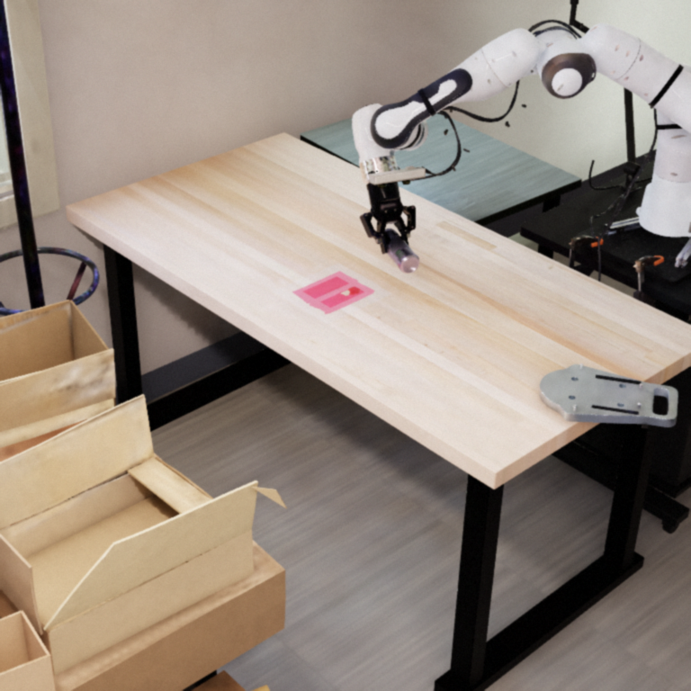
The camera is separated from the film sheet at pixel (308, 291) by 10.0 feet.
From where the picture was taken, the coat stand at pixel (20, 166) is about 9.6 feet away.
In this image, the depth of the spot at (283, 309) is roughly 9.7 feet.
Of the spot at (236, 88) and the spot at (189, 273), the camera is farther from the spot at (236, 88).
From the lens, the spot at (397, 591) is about 10.6 feet away.
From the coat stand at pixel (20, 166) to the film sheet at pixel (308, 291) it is 2.4 feet.
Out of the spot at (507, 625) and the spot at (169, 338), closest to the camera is the spot at (507, 625).
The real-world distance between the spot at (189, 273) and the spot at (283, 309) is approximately 0.9 feet.
